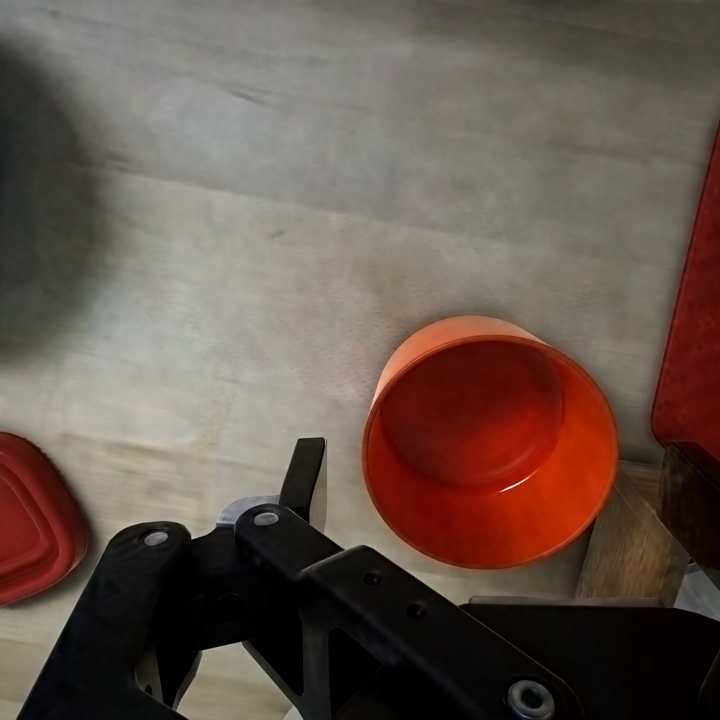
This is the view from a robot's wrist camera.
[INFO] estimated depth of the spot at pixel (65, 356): 0.224 m
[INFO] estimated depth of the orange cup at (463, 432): 0.214 m
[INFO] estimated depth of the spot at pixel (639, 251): 0.207 m
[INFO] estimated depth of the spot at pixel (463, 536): 0.196 m
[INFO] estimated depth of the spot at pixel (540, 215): 0.205 m
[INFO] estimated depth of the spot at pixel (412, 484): 0.214 m
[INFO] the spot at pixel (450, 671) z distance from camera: 0.071 m
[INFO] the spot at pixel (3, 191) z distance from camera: 0.209 m
